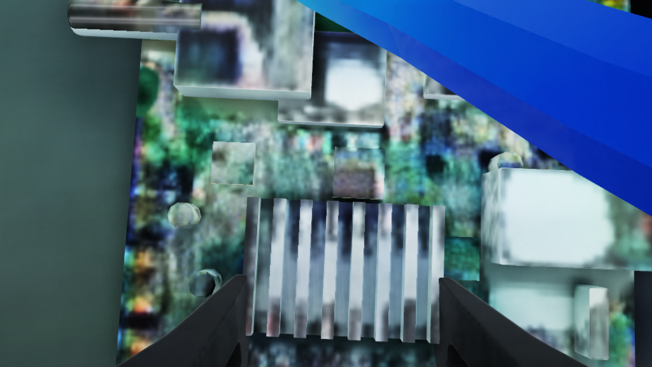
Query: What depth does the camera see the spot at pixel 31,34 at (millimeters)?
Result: Looks like 141 mm.
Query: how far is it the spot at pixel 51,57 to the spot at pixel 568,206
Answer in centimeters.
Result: Close to 14.0 cm.
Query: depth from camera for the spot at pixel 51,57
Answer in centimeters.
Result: 14.1 cm or so.
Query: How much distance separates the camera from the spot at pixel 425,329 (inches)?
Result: Approximately 4.4 in.
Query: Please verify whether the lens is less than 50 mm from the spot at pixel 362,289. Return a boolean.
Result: false
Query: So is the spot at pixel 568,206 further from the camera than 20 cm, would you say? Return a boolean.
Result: false
